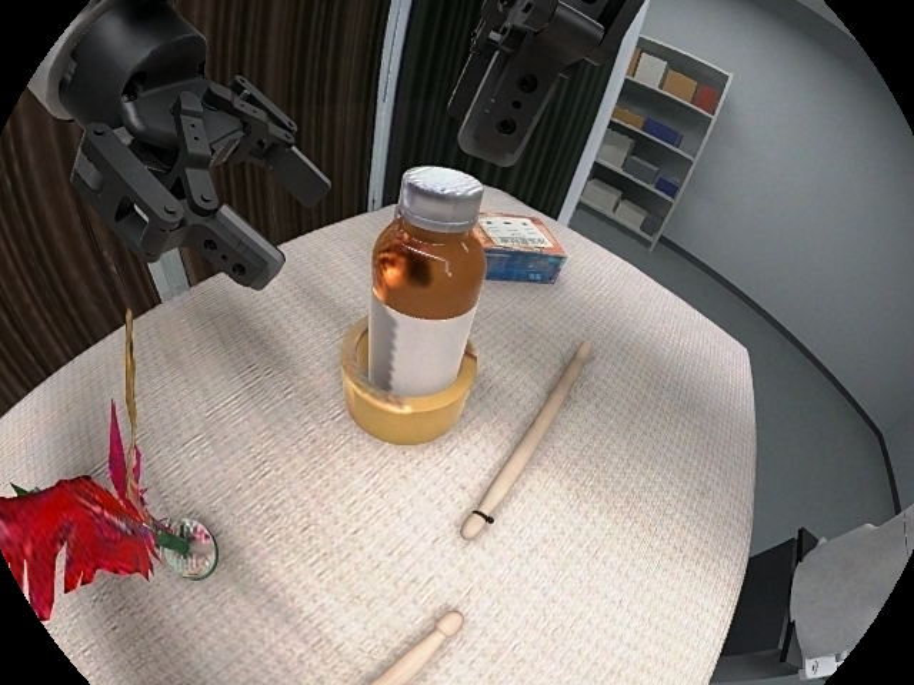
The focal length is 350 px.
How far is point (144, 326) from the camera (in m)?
0.25
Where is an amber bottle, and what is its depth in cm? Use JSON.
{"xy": [423, 269], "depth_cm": 15.7}
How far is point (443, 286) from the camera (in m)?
0.16
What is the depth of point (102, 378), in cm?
19.6
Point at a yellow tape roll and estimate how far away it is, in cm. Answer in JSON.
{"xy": [387, 414], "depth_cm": 21.0}
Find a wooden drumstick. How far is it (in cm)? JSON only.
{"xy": [541, 427], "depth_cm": 25.9}
